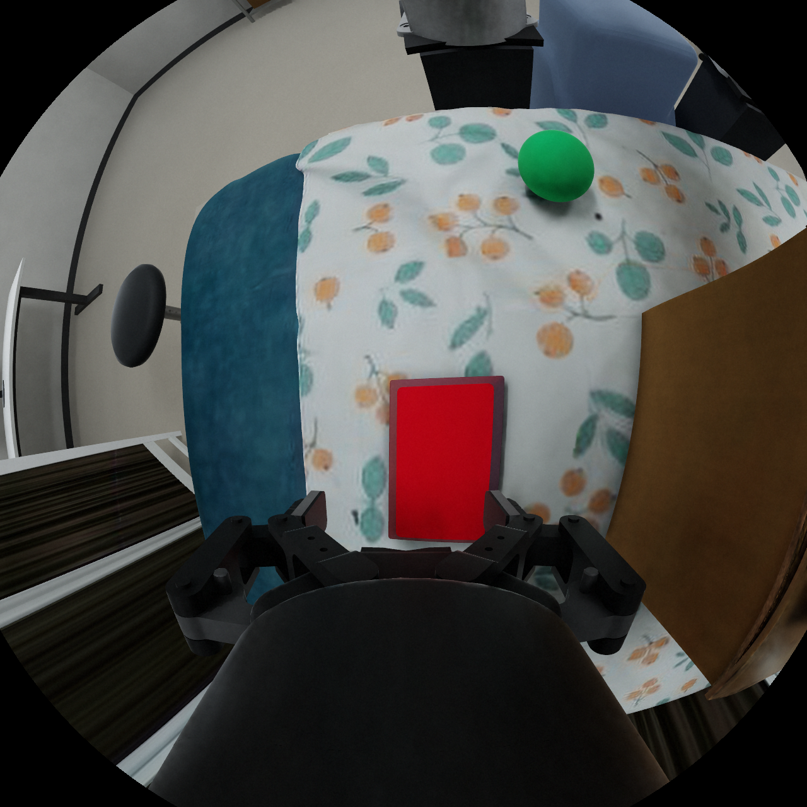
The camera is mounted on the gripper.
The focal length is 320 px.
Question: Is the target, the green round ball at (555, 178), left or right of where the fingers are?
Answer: right

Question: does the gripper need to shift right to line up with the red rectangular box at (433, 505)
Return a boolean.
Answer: true

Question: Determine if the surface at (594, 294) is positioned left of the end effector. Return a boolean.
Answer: false

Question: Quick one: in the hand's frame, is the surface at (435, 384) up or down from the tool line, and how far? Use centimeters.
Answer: 6.6 cm up

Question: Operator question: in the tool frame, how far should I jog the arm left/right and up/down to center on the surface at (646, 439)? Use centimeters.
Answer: 17.1 cm to the right, then 3.0 cm up

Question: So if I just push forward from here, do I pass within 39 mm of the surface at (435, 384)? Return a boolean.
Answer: false

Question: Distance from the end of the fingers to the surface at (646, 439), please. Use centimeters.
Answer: 17.4 cm

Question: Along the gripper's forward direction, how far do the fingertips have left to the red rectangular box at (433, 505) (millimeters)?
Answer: 60 mm

